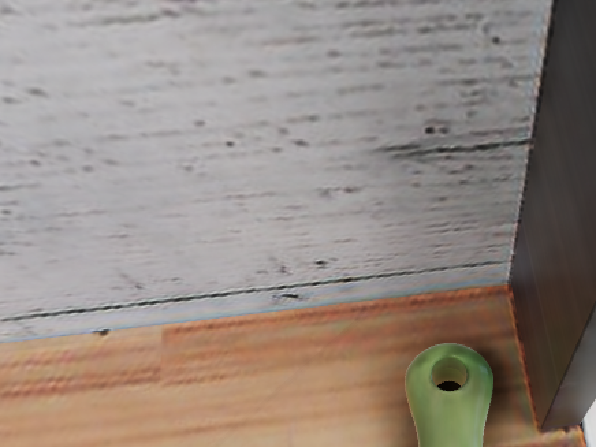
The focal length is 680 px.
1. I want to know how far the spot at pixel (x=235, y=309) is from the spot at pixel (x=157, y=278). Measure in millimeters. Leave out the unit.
26
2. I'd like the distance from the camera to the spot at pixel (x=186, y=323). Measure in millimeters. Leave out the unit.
205
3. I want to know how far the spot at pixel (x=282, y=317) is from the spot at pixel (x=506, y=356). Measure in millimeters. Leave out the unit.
66
